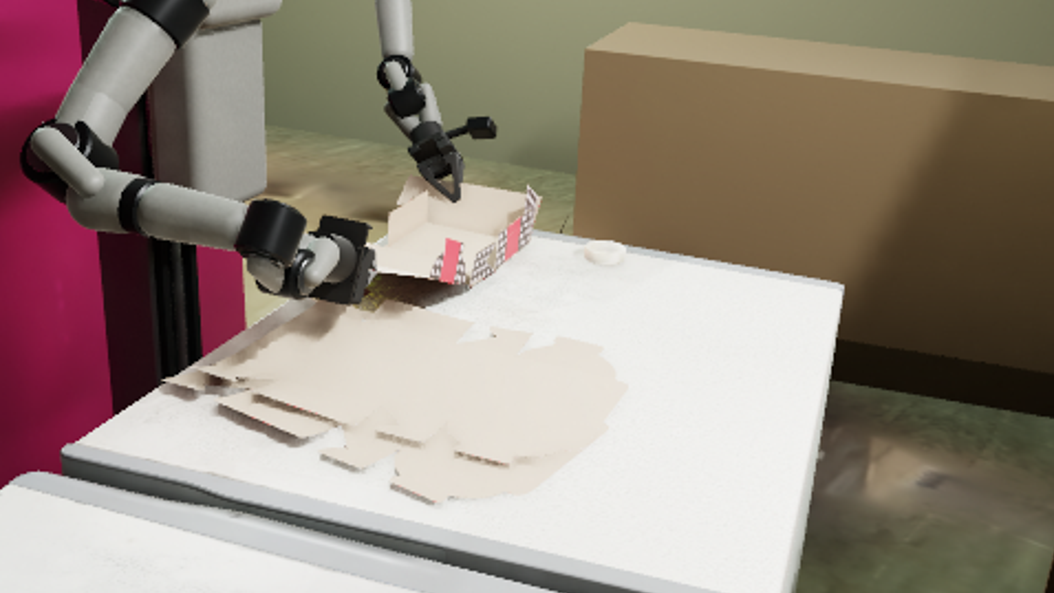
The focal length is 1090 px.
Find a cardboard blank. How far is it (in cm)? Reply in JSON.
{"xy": [338, 382], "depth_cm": 123.5}
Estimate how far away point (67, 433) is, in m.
2.267
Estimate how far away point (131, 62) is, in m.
1.286
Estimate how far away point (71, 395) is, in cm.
226.2
